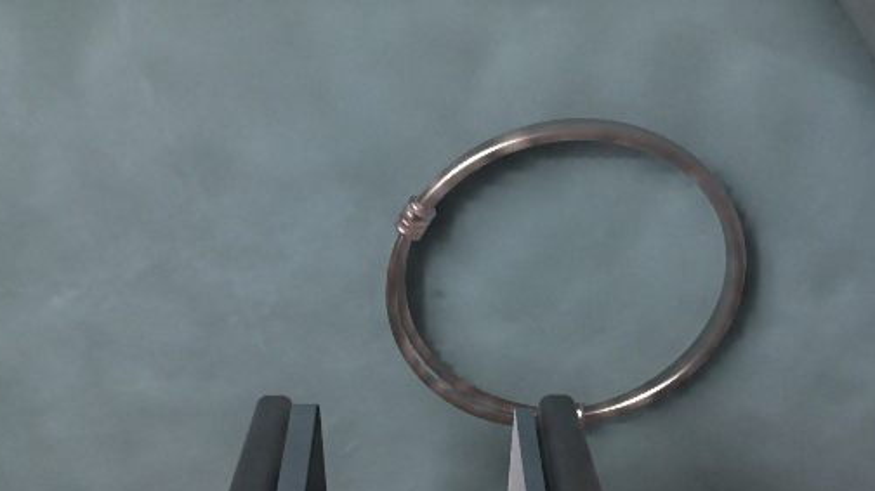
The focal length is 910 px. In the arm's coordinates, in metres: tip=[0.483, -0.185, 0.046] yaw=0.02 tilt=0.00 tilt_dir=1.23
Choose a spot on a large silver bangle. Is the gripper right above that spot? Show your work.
Large silver bangle: at (627, 134)
Where the gripper would land: (416, 344)
Offset right in the image ≈ 0.025 m
Offset up in the image ≈ 0.033 m
Image right, in the arm's axes = (cos(yaw), sin(yaw)) = (cos(0.02), sin(0.02)) = (1.000, 0.020)
Image up, in the arm's axes = (-sin(yaw), cos(yaw)) = (-0.020, 1.000)
Move = offset right × image right + offset up × image up = 0.025 × (1.000, 0.020) + 0.033 × (-0.020, 1.000) = (0.024, 0.034) m
Target = tip + move = (0.483, -0.185) + (0.024, 0.034) = (0.507, -0.151) m
Length of the move = √(0.024² + 0.034²) = 0.042 m
Lined up (within 0.02 m)? 0.042 ≥ 0.02, so no
